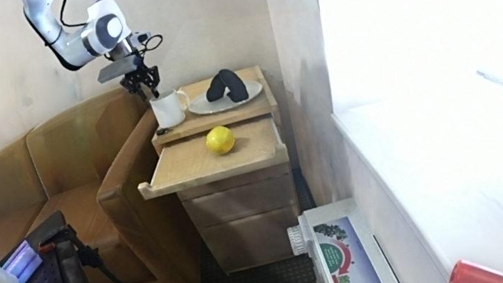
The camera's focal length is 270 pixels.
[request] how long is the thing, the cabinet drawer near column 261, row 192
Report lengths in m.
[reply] ~0.382 meters.
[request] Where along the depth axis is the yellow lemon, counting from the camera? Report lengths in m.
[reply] ~0.628 meters.
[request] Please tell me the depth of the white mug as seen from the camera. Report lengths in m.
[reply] ~0.755 meters.
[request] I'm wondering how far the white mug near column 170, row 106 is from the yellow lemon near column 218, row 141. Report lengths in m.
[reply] ~0.260 meters.
